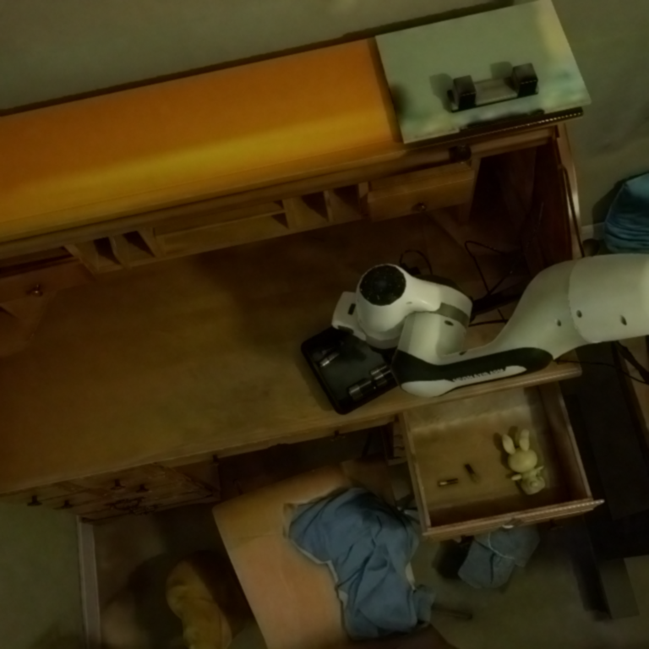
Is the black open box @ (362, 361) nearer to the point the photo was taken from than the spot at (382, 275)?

Nope.

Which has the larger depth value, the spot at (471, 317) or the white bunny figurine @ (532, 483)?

The white bunny figurine @ (532, 483).

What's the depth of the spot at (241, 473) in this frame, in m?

2.21 meters.

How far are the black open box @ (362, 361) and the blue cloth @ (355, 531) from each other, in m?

0.44 meters.

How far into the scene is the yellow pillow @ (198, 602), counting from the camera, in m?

1.82 meters.

